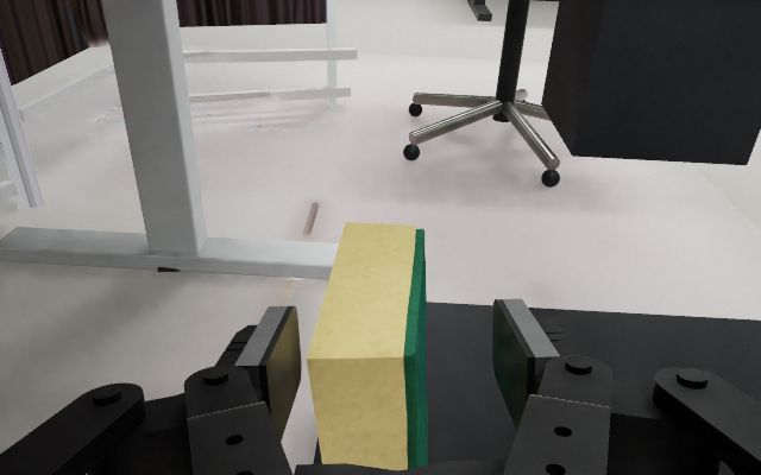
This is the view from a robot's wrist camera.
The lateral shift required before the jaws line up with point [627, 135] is 18.8 cm right.
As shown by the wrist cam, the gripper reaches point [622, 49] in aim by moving up.
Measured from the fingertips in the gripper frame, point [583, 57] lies 15.1 cm right, 8.7 cm up and 34.5 cm forward.
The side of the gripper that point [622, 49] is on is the right.
